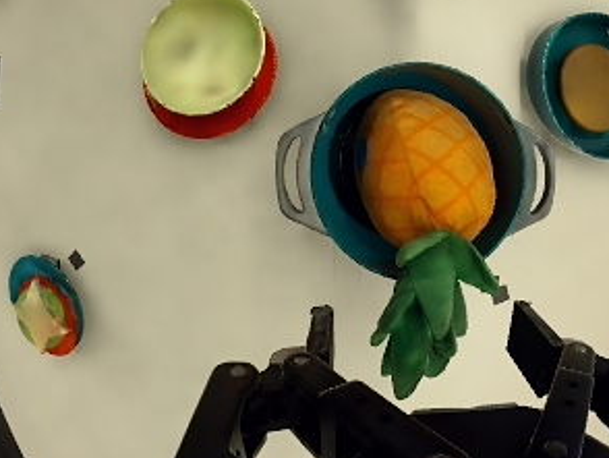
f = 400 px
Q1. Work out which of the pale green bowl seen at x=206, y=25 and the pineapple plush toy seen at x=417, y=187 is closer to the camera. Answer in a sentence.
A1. When the pale green bowl seen at x=206, y=25 and the pineapple plush toy seen at x=417, y=187 are compared by distance to the camera, the closer is the pineapple plush toy.

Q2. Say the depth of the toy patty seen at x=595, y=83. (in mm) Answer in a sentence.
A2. Along the camera's viewing axis, the toy patty seen at x=595, y=83 is 224 millimeters out.

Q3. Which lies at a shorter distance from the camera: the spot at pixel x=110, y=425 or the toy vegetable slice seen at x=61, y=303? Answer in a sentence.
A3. Of the two, the spot at pixel x=110, y=425 and the toy vegetable slice seen at x=61, y=303, the one nearest the camera is the toy vegetable slice seen at x=61, y=303.

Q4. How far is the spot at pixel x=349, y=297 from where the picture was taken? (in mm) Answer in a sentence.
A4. In camera coordinates, the spot at pixel x=349, y=297 has a depth of 302 millimeters.

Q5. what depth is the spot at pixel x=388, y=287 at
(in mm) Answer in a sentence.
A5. The spot at pixel x=388, y=287 lies at roughly 296 millimeters from the camera.

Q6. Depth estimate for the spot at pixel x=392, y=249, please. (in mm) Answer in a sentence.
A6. Seen from the camera, the spot at pixel x=392, y=249 lies at a depth of 249 millimeters.

